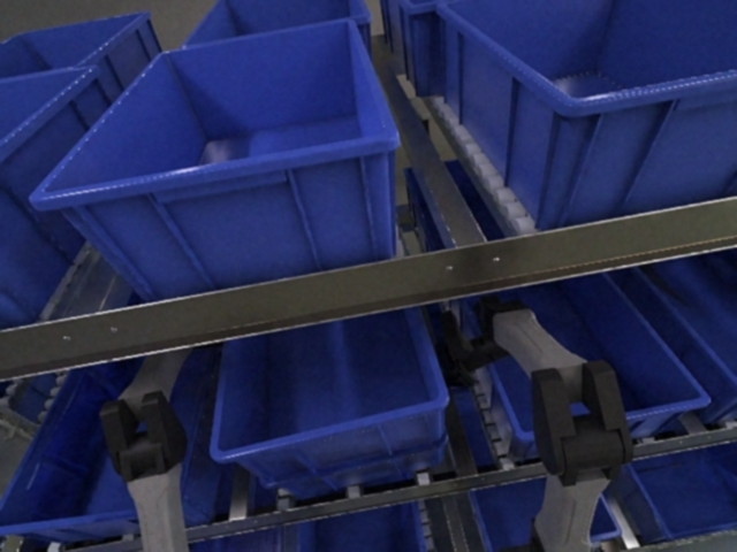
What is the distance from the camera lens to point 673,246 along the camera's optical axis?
0.523 m

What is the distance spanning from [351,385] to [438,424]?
0.730 ft

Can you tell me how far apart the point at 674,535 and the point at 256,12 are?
5.981 ft

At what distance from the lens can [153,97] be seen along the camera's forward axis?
63.7cm

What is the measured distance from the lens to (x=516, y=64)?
45.8 cm

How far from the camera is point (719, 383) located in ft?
2.544

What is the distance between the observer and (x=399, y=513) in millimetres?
1285

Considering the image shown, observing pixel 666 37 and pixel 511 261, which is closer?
pixel 511 261

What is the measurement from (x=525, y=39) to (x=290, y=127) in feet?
1.651

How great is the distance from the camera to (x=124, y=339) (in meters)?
0.508

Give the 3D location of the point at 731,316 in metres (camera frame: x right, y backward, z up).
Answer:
(0.952, -1.013, -0.107)

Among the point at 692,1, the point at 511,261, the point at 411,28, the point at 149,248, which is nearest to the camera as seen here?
the point at 149,248

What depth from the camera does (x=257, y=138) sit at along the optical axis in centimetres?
80.3

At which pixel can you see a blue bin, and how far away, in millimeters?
[319,484], 799 millimeters

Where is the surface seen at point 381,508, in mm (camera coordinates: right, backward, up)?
(45, -1300, -784)

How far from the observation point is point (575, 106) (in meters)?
0.372

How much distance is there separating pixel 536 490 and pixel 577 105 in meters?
1.314

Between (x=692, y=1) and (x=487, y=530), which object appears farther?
(x=487, y=530)
